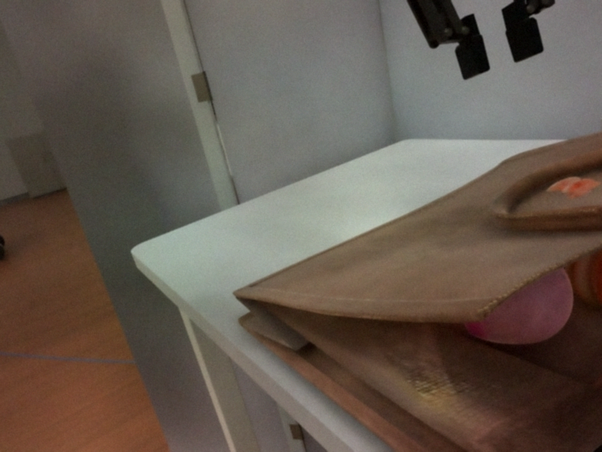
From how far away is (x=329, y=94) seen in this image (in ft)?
2.71

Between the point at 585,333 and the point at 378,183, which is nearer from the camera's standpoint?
the point at 585,333

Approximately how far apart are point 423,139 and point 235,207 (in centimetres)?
42.0

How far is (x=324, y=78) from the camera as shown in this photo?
812 mm

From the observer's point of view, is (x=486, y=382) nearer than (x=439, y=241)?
Yes

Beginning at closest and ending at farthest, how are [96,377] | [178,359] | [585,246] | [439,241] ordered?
[585,246] → [439,241] → [178,359] → [96,377]

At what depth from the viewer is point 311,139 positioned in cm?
81.7

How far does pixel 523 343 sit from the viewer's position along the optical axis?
0.26 m

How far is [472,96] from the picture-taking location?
76.6 centimetres

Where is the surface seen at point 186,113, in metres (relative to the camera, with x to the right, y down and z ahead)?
(-0.187, -0.183, 0.713)

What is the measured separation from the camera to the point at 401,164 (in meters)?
0.75

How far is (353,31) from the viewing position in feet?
2.74

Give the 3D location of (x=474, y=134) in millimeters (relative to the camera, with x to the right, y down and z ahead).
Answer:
(313, -164, 790)

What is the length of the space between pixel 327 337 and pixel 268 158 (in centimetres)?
52.9

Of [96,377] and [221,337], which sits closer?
[221,337]

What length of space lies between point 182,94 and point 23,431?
1407 millimetres

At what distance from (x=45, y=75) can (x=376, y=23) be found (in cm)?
62.0

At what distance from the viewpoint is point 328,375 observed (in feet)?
0.93

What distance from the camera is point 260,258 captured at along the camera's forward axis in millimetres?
500

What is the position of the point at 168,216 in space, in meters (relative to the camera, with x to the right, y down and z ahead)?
(-0.244, -0.017, 0.805)

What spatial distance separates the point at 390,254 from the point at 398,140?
69.3 centimetres

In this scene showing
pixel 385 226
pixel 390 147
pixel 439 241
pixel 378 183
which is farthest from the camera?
pixel 390 147
